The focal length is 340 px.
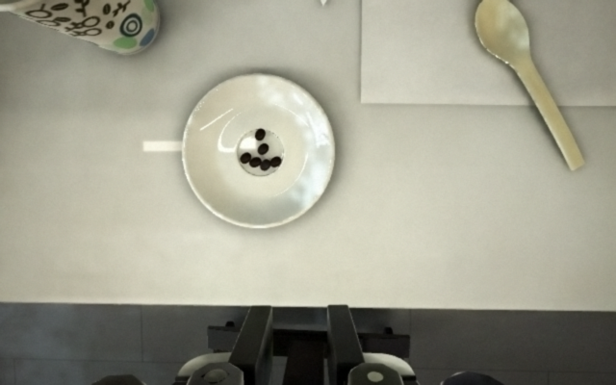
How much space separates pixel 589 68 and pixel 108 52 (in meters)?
0.39

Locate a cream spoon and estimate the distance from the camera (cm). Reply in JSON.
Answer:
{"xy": [506, 23], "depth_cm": 26.6}

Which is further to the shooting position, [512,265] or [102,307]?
[102,307]

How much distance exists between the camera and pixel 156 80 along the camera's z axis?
0.29 m

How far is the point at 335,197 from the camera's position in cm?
28.4

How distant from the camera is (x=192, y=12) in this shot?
0.28 m

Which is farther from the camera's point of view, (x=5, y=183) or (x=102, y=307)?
(x=102, y=307)

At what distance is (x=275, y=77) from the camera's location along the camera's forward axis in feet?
0.86

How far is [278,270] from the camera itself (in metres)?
0.29

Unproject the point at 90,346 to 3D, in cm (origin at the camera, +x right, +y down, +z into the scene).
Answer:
(-76.7, 54.6, 121.1)

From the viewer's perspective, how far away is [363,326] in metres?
1.16

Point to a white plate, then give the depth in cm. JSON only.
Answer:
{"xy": [218, 171], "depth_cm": 28.2}

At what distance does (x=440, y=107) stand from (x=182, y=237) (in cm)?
23.9

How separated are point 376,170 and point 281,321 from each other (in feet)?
3.33

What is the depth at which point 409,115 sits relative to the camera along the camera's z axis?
0.28m

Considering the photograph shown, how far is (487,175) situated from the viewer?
0.911ft

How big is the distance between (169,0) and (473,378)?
324 mm

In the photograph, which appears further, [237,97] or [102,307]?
[102,307]

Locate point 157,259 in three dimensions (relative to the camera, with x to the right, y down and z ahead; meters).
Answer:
(-0.129, 0.057, 0.294)
